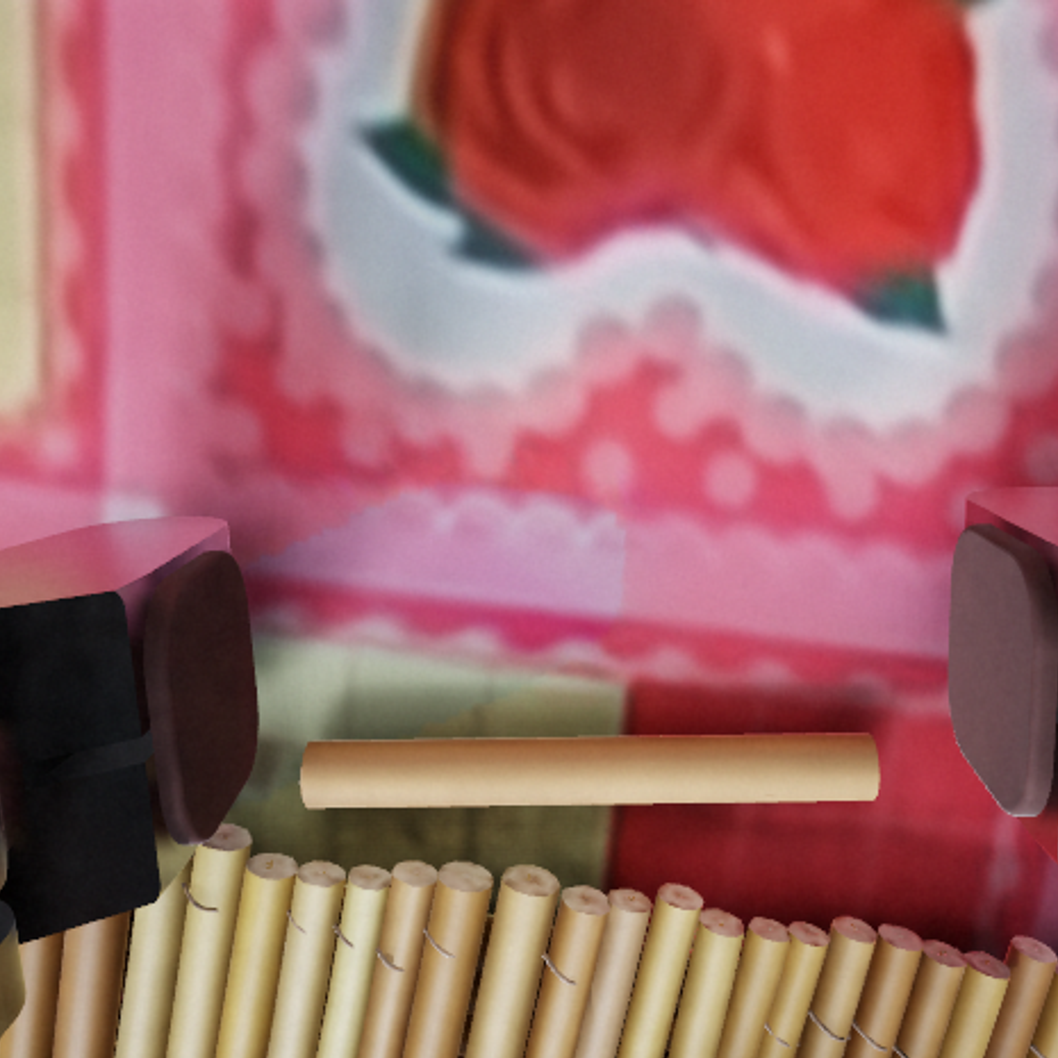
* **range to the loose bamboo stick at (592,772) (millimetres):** 146
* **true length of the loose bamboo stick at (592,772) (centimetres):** 8.2
